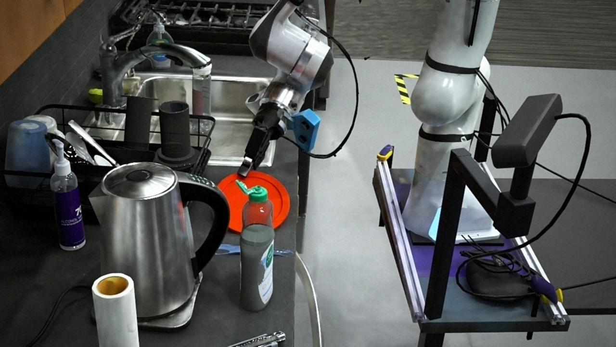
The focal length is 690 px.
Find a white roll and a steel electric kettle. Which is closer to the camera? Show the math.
White roll: at (106, 288), depth ≈ 92.0 cm
Steel electric kettle: at (134, 233), depth ≈ 105.1 cm
Depths: 92.0 < 105.1
Answer: white roll
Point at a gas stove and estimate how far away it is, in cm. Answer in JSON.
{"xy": [233, 10], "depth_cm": 236.5}
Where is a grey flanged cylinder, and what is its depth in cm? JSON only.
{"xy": [135, 139], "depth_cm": 150.8}
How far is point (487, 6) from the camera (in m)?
1.28
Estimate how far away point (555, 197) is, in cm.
177.4
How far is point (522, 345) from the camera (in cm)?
238.1
